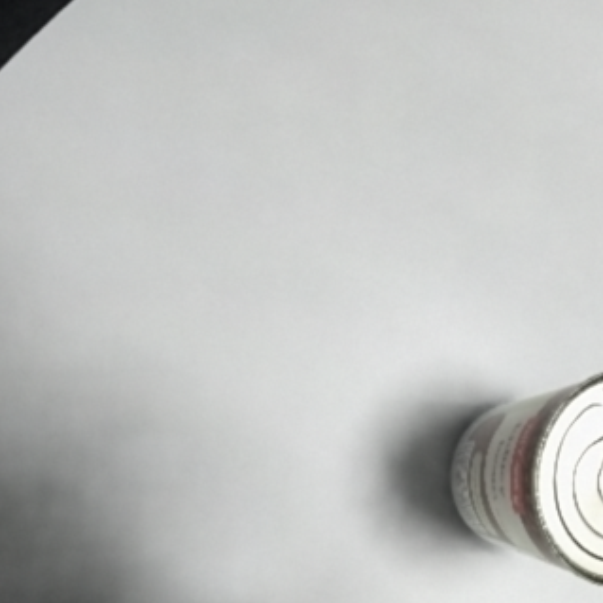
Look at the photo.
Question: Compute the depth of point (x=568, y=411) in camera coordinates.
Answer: 18.8 centimeters.

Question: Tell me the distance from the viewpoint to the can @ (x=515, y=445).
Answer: 20.8 centimeters.

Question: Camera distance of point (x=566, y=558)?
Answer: 17.6 centimeters.

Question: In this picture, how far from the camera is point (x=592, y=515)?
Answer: 18.1 centimeters.

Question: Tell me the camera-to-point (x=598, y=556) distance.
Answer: 17.6 centimeters.

